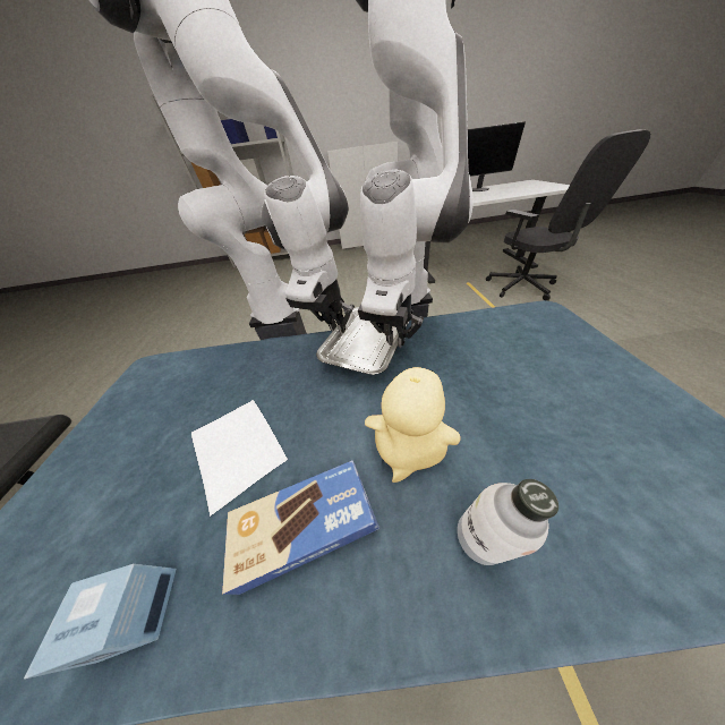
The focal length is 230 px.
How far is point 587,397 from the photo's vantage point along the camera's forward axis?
0.488 meters

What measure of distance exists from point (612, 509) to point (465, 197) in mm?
534

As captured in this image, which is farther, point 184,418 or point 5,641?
point 184,418

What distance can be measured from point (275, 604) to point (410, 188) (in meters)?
0.598

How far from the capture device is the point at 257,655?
27.9cm

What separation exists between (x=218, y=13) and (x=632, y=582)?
3.194 feet

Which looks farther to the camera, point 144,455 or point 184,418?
point 184,418

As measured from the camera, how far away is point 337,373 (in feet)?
2.014

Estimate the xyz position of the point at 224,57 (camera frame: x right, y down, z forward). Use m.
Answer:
(-0.211, -0.467, 0.345)

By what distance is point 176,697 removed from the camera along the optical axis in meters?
0.262

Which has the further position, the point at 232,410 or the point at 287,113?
the point at 232,410

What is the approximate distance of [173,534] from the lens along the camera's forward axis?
380mm

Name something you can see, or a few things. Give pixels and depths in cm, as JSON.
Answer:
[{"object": "bottle", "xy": [508, 540], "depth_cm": 21.8}, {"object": "small light blue box", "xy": [96, 604], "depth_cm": 26.4}, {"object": "white rectangular sheet", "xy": [225, 470], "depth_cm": 44.7}, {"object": "yellow plush toy", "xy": [419, 414], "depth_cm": 29.6}]

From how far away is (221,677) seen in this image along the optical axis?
0.269 meters

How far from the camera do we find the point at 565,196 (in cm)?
155.8

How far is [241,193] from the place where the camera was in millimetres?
590

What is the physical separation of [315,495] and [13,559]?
0.524m

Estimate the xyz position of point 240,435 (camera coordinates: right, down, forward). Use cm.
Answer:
(-27.0, 16.2, 50.1)
